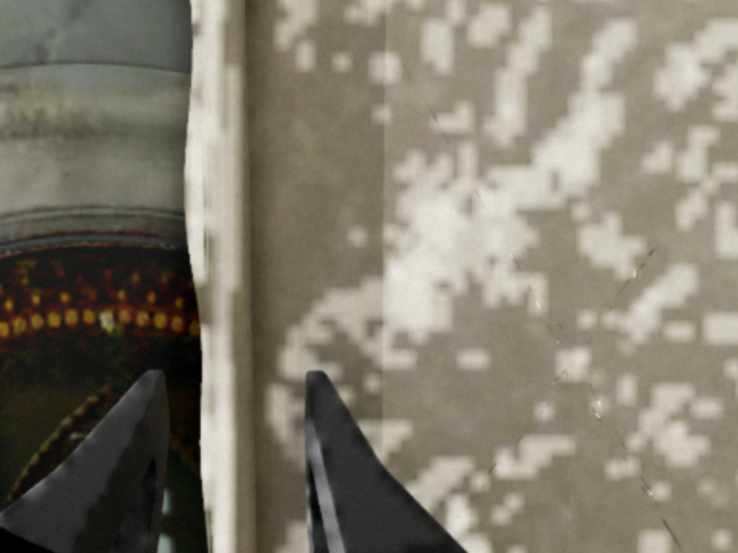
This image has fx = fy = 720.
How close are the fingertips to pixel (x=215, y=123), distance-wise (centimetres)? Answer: 5.4 centimetres.
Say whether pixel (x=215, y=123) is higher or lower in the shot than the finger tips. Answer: Higher.
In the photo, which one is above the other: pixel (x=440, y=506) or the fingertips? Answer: The fingertips.
